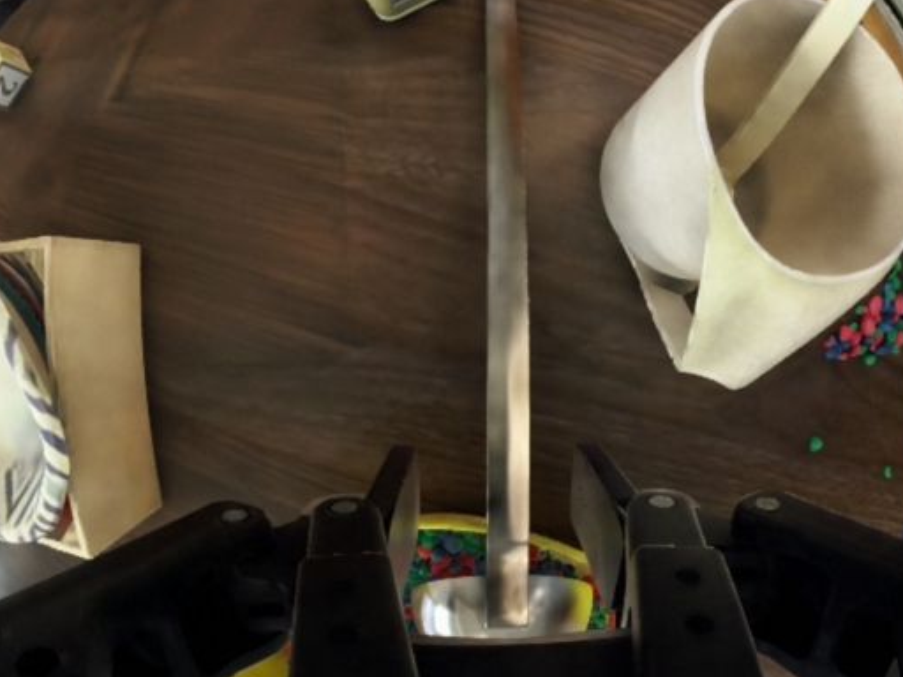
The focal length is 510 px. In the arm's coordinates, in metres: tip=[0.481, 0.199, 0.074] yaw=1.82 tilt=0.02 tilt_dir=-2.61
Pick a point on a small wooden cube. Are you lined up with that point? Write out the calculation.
Small wooden cube: pixel (11, 67)
Where the gripper would land: (494, 451)
Error right in the image ≈ -0.272 m
Error up in the image ≈ 0.181 m
Image right, in the arm's axes = (cos(yaw), sin(yaw)) = (cos(1.82), sin(1.82)) = (-0.247, 0.969)
Image up, in the arm's axes = (-sin(yaw), cos(yaw)) = (-0.969, -0.247)
Move = error right × image right + error up × image up = -0.272 × (-0.247, 0.969) + 0.181 × (-0.969, -0.247) = (-0.108, -0.308) m
Goal = tip + move = (0.481, 0.199) + (-0.108, -0.308) = (0.373, -0.109) m
Distance to move = √((-0.108)² + (-0.308)²) = 0.326 m
Lined up (within 0.02 m)? 0.326 ≥ 0.02, so no
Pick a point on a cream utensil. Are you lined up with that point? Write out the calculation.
Cream utensil: pixel (783, 106)
Where the gripper would land: (494, 451)
Error right in the image ≈ 0.087 m
Error up in the image ≈ 0.105 m
Image right, in the arm's axes = (cos(yaw), sin(yaw)) = (cos(1.82), sin(1.82)) = (-0.247, 0.969)
Image up, in the arm's axes = (-sin(yaw), cos(yaw)) = (-0.969, -0.247)
Move = error right × image right + error up × image up = 0.087 × (-0.247, 0.969) + 0.105 × (-0.969, -0.247) = (-0.123, 0.058) m
Goal = tip + move = (0.481, 0.199) + (-0.123, 0.058) = (0.358, 0.257) m
Distance to move = √((-0.123)² + 0.058²) = 0.136 m
Lined up (within 0.02 m)? 0.136 ≥ 0.02, so no
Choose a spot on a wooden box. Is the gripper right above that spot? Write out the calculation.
Wooden box: pixel (94, 270)
Where the gripper would land: (494, 451)
Error right in the image ≈ -0.165 m
Error up in the image ≈ 0.057 m
Image right, in the arm's axes = (cos(yaw), sin(yaw)) = (cos(1.82), sin(1.82)) = (-0.247, 0.969)
Image up, in the arm's axes = (-sin(yaw), cos(yaw)) = (-0.969, -0.247)
Move = error right × image right + error up × image up = -0.165 × (-0.247, 0.969) + 0.057 × (-0.969, -0.247) = (-0.014, -0.174) m
Goal = tip + move = (0.481, 0.199) + (-0.014, -0.174) = (0.467, 0.025) m
Distance to move = √((-0.014)² + (-0.174)²) = 0.175 m
Lined up (within 0.02 m)? 0.175 ≥ 0.02, so no
